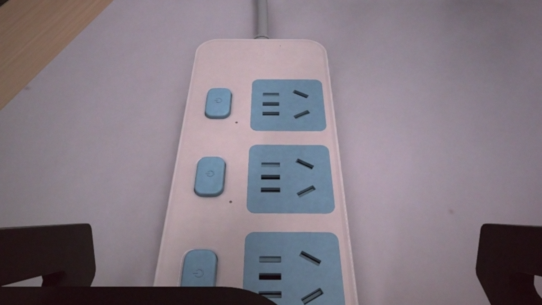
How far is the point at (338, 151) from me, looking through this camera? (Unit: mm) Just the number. 179
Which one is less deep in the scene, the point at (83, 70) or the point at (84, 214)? point at (84, 214)
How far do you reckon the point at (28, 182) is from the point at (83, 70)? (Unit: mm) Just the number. 82
